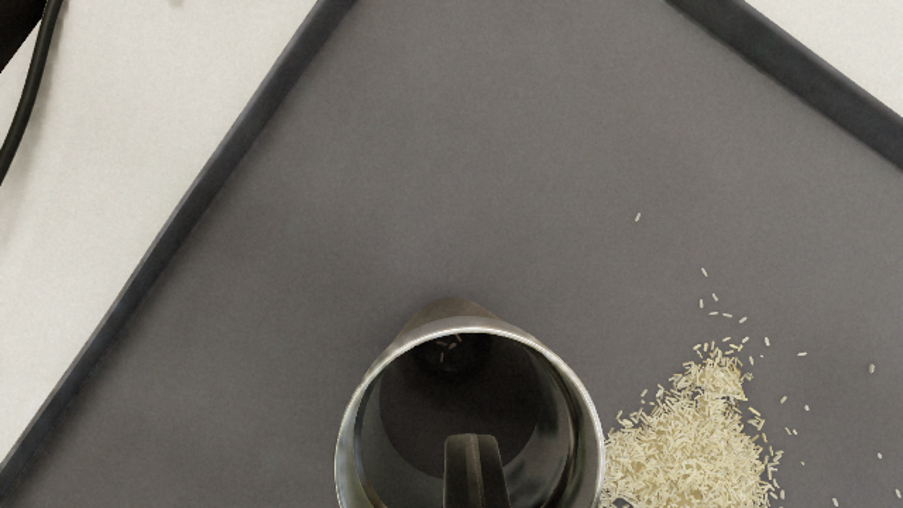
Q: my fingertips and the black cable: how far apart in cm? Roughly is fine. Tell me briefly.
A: Distance from the fingertips to the black cable: 36 centimeters.
